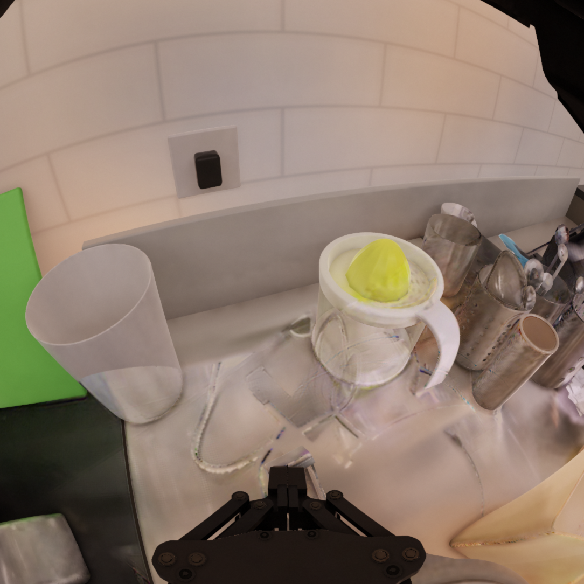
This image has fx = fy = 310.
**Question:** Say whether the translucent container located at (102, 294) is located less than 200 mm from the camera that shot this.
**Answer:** no

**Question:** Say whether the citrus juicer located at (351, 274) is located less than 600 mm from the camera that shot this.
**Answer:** yes

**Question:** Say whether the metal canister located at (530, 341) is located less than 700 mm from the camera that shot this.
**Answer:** yes

